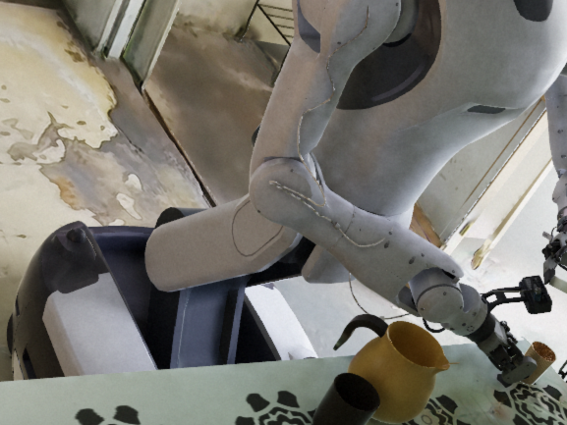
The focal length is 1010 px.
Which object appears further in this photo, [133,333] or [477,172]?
[477,172]

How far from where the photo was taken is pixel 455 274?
1.580 m

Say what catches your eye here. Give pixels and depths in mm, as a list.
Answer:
- mustard-orange jug (384, 362): 1462 mm
- dark door rail (209, 195): 3240 mm

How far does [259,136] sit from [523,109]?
39.9 cm

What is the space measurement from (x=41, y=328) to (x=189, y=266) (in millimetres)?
339

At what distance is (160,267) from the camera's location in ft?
6.664

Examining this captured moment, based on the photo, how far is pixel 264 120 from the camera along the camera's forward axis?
1.464 m

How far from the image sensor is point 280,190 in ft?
4.822

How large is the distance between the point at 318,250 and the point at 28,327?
0.707 meters

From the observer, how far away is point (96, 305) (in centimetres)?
203.7

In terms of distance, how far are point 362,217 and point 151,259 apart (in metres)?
0.650

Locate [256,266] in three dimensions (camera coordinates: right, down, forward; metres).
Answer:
(-0.047, 0.096, 1.793)

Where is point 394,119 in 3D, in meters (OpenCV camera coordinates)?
(0.165, -0.139, 1.516)

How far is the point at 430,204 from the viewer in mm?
3212

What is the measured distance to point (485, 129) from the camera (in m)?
1.573

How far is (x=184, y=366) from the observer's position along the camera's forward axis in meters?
2.105

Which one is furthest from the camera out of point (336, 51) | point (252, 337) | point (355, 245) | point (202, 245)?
point (252, 337)

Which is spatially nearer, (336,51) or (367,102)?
(336,51)
